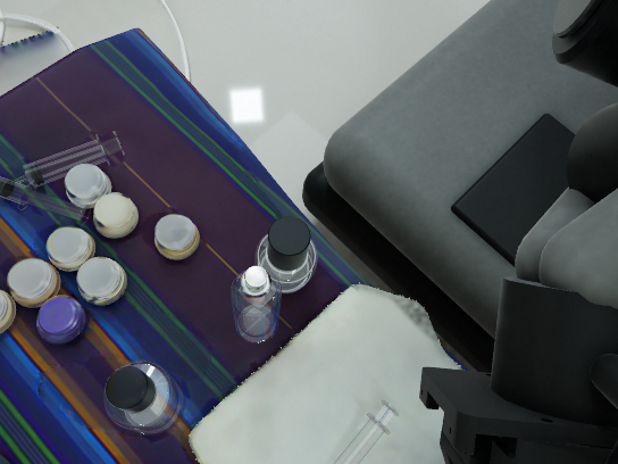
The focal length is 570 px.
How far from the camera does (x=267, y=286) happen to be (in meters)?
0.33

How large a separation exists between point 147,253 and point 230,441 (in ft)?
0.49

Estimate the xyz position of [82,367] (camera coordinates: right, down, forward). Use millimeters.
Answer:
(-157, 94, 395)

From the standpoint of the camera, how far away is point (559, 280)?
206 mm

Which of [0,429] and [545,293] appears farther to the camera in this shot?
[0,429]

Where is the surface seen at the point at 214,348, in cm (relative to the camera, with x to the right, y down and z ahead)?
(-6.8, 8.3, 40.7)

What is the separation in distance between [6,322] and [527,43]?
1.792ft

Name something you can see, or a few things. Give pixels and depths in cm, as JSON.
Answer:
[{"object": "clear syringe", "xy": [365, 435], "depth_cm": 37.5}, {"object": "screw cap", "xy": [178, 238], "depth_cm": 41.8}, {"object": "black cylinder", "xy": [290, 230], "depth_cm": 36.8}, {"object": "clear glass bottle", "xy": [262, 321], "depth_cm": 35.4}]

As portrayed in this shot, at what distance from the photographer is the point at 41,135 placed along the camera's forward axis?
458 millimetres

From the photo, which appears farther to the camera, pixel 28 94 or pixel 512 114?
pixel 512 114

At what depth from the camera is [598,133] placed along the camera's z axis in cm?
22.7

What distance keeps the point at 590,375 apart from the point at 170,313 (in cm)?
29.2

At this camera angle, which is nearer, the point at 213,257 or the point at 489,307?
the point at 213,257

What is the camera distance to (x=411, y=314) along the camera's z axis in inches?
16.53

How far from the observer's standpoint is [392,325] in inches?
16.36

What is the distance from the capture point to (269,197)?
17.88 inches

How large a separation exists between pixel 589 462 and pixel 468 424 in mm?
43

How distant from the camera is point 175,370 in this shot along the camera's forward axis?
39.9cm
